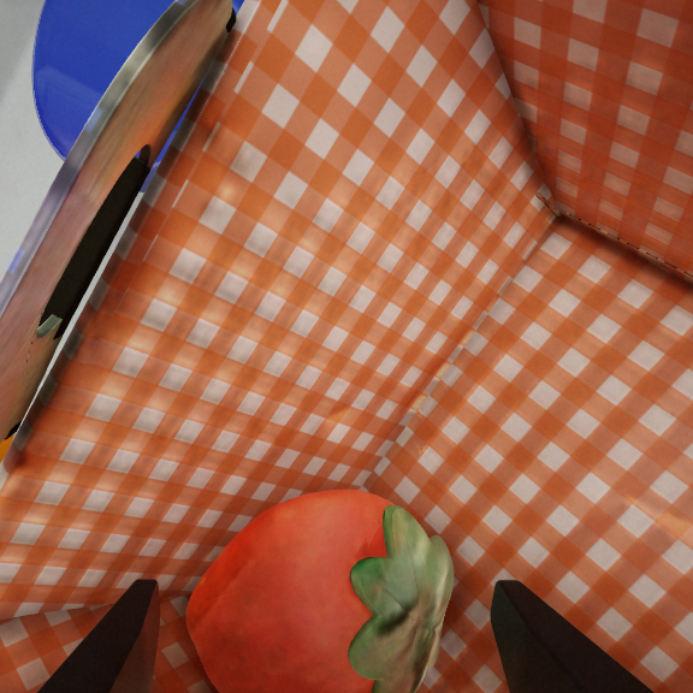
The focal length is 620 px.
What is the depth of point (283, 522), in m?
0.128
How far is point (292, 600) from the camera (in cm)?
12.2
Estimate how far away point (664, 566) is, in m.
0.136
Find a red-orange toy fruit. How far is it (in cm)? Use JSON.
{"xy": [282, 578], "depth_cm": 12.3}
